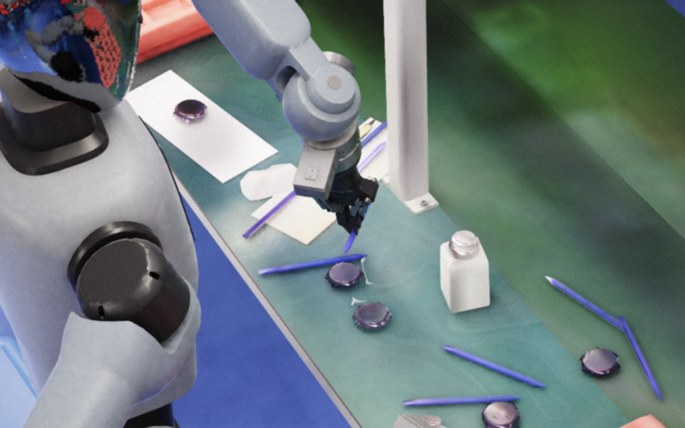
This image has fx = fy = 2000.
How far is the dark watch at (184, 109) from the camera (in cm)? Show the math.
Real size ≈ 5.0 cm
Edge pixels: (174, 106), (205, 115)
Size in the image = sqrt((205 - 174)^2 + (115 - 106)^2) = 32 px
Depth = focal length * real size / size in the image = 2000 * 5.0 / 32 = 312.5 cm
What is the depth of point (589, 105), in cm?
297.4
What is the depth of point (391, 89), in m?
2.72
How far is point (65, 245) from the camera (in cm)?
205.2
